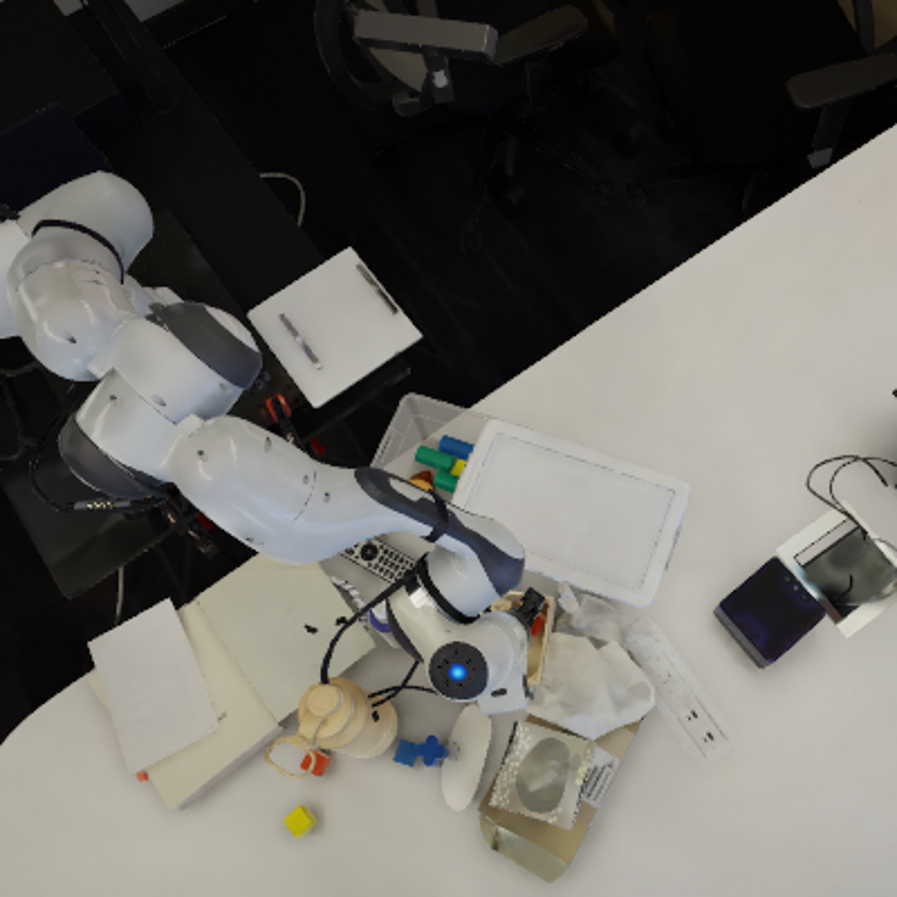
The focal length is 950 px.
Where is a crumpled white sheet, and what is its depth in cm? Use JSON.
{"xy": [566, 700], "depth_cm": 136.0}
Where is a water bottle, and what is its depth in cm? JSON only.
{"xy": [380, 734], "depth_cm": 133.6}
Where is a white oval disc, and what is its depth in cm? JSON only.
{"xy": [465, 738], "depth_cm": 141.2}
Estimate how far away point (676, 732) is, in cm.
140.4
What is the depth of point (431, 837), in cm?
136.7
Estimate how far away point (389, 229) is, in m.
2.644
